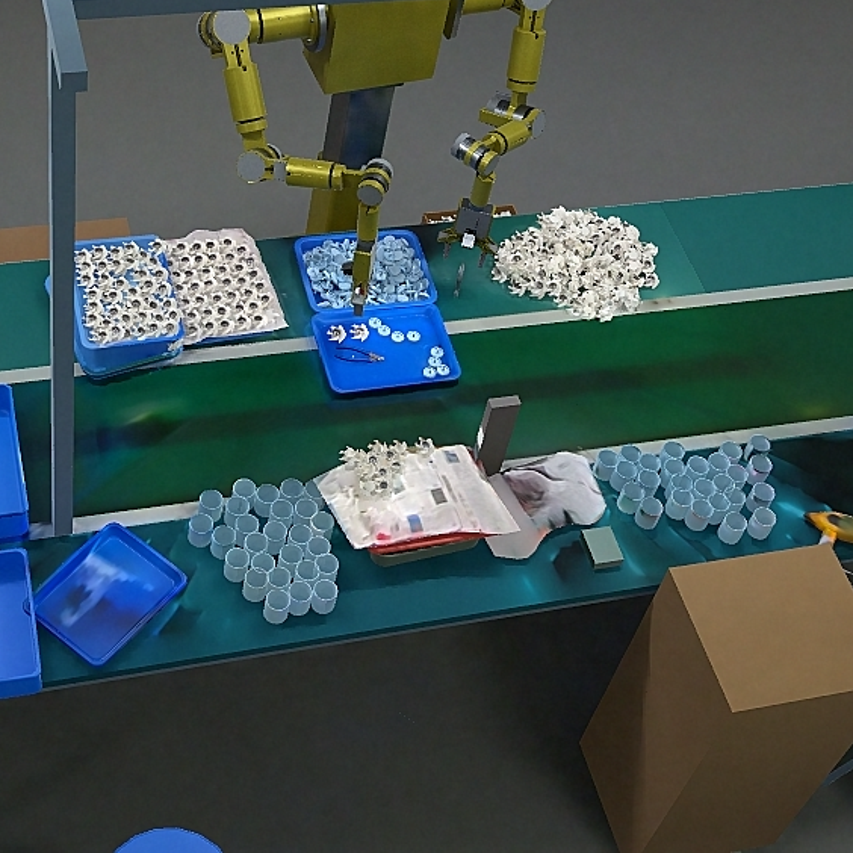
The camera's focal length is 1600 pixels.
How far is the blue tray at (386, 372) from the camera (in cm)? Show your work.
Real span ≈ 33.7 cm
Opposite edges: (319, 355), (449, 340)
Span in pixels = sqrt((449 - 319)^2 + (355 - 340)^2) = 131 px
Distance = focal length * real span / span in pixels = 1600 * 33.7 / 131 = 411.6 cm
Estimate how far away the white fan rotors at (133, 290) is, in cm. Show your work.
Real span ≈ 21.5 cm
Opposite edges: (83, 297), (170, 286)
Span in pixels = sqrt((170 - 83)^2 + (297 - 286)^2) = 88 px
Distance = focal length * real span / span in pixels = 1600 * 21.5 / 88 = 390.9 cm
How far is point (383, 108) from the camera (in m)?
4.119
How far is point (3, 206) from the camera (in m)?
5.200
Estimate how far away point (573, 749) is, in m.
4.130
